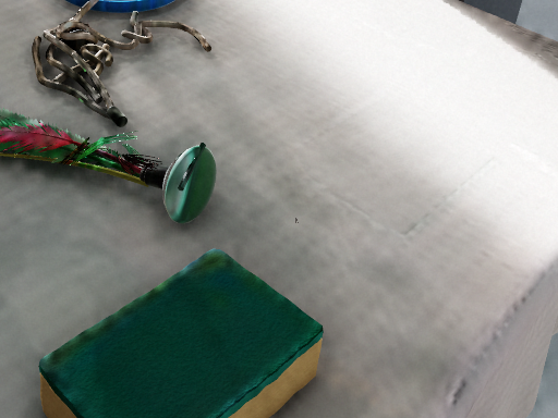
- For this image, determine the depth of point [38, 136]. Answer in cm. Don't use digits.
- forty-two centimetres
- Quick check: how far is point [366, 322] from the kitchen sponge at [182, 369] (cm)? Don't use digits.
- ten centimetres
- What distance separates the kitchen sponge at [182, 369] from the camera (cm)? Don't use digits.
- thirty-one centimetres
